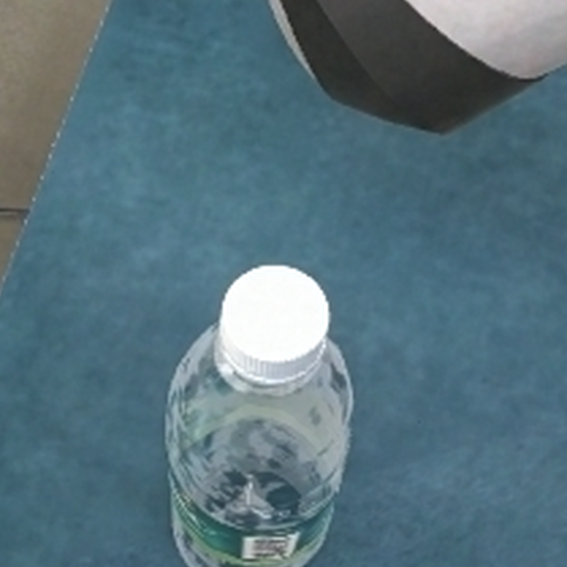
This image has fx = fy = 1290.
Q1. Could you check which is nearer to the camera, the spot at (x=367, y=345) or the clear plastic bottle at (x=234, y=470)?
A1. clear plastic bottle at (x=234, y=470)

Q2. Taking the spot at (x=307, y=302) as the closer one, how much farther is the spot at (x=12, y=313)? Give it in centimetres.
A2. 23.5

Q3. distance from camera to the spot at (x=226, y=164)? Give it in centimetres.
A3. 64.5

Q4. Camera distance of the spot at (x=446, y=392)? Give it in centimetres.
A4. 60.0

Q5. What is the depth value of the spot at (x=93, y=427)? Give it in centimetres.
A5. 58.1

